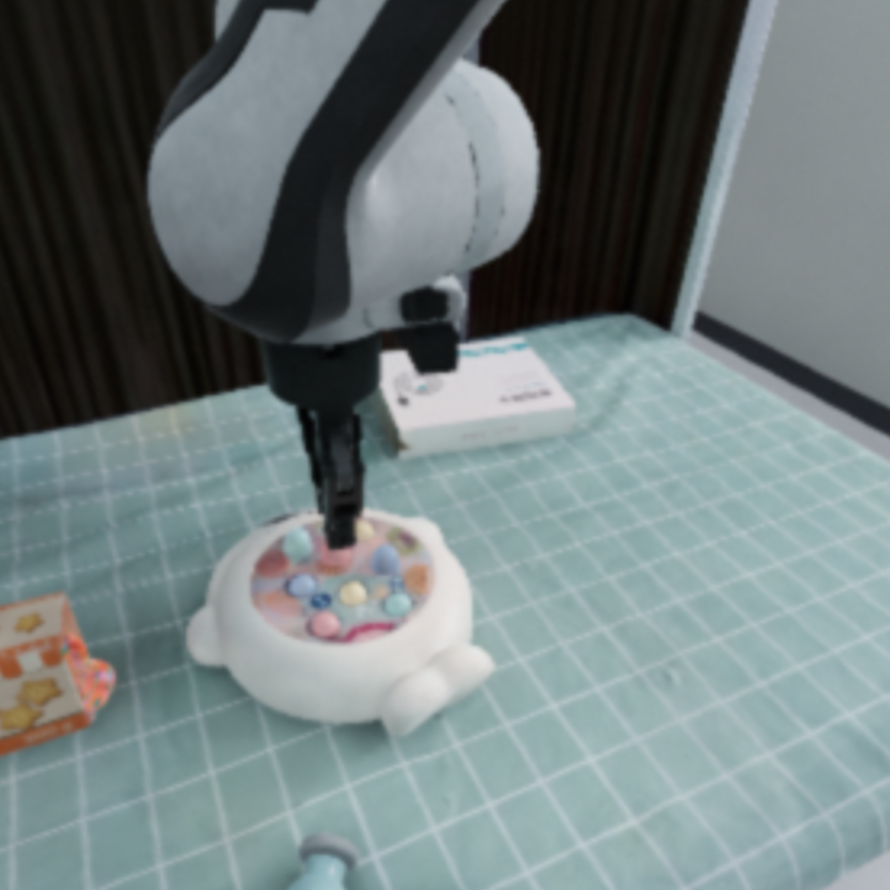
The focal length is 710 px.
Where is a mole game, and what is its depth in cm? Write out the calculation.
Location: (274, 596)
Edges: (209, 591), (471, 637)
Size in pixels = √((471 - 209)² + (637 - 591)²) = 266 px
Physical size ≈ 20.6 cm
Depth = focal length · physical size / size in pixels = 710 · 20.6 / 266 = 55.0 cm
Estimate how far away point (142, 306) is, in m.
0.897
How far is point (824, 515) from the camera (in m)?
0.709
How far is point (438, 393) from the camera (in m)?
0.797
